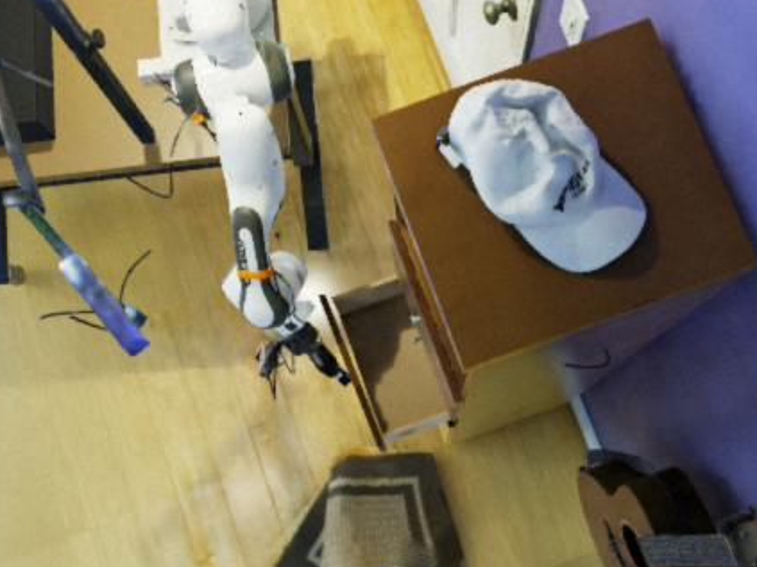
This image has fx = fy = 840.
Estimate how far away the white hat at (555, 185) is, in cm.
106.0
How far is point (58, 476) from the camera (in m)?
2.61
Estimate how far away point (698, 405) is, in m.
1.54
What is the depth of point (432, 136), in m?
1.13
